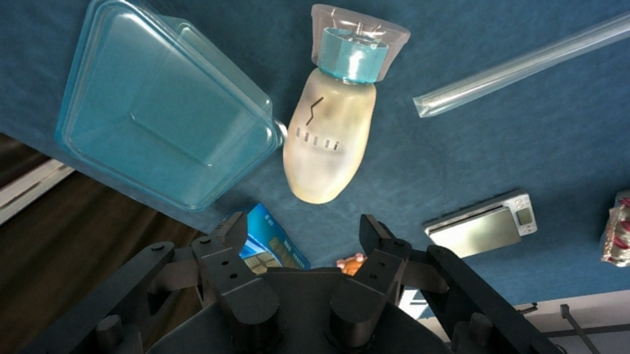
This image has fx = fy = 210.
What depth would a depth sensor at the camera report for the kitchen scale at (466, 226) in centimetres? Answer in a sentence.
The estimated depth of the kitchen scale at (466, 226) from the camera is 27.3 centimeters.
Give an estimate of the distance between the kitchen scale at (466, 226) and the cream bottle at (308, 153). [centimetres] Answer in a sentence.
As the crow flies, the kitchen scale at (466, 226) to the cream bottle at (308, 153) is 24.7 centimeters.
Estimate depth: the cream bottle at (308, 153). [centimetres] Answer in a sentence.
The photo places the cream bottle at (308, 153) at a depth of 16.5 centimeters.
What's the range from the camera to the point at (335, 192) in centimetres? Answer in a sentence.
The point at (335, 192) appears at a camera distance of 19.5 centimeters.
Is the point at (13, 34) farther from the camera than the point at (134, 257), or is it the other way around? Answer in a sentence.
Depth comparison of the point at (13, 34) and the point at (134, 257): the farther is the point at (13, 34).
